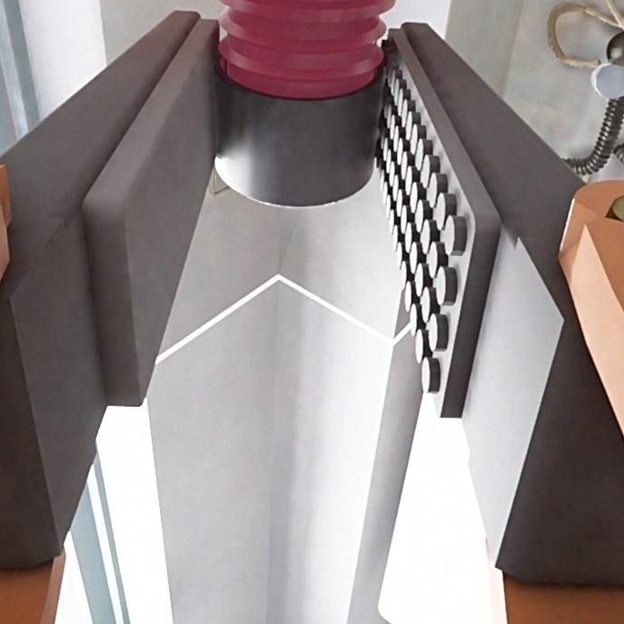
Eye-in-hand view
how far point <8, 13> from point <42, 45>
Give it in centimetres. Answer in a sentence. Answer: Point <8, 13> and point <42, 45> sit about 3.5 centimetres from each other.
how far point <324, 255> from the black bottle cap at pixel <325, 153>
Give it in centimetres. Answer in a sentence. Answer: Point <324, 255> and the black bottle cap at pixel <325, 153> sit about 70.0 centimetres from each other.
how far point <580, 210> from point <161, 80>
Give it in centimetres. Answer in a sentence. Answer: Point <580, 210> and point <161, 80> sit about 5.0 centimetres from each other.
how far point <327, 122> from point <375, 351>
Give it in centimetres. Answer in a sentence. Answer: Point <327, 122> and point <375, 351> sit about 73.3 centimetres from each other.
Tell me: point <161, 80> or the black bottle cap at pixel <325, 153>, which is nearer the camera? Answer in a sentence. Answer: When point <161, 80> and the black bottle cap at pixel <325, 153> are compared by distance to the camera, the closer is point <161, 80>.
